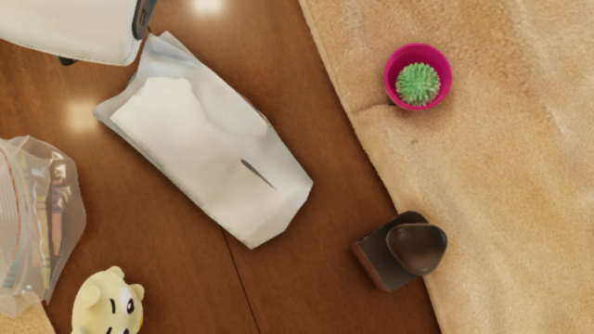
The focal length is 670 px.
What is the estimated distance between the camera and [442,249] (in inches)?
18.90

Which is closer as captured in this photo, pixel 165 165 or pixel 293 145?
pixel 165 165

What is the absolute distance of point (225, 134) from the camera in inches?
23.26

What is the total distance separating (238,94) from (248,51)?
0.055 meters

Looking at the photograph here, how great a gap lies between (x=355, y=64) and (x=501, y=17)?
14.9 centimetres

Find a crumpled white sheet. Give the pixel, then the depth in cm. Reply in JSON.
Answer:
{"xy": [188, 97], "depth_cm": 60.0}

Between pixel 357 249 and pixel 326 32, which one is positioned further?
pixel 326 32

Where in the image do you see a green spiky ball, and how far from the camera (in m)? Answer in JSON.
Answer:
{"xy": [412, 79], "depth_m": 0.581}

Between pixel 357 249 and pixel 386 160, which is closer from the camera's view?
pixel 357 249

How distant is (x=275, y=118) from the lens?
2.025ft

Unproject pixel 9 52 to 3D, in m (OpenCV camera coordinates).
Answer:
(-0.264, -0.105, 0.618)

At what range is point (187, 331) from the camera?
1.914 ft

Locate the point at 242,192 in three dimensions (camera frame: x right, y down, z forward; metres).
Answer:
(-0.046, 0.022, 0.576)

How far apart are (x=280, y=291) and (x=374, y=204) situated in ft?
0.376

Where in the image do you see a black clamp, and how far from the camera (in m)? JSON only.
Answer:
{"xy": [418, 246], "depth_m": 0.478}

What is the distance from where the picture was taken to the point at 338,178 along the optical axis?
61.0 centimetres

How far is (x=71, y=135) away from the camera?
60.7 cm

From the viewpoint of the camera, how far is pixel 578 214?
23.70 inches

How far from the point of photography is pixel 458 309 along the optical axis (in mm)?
566
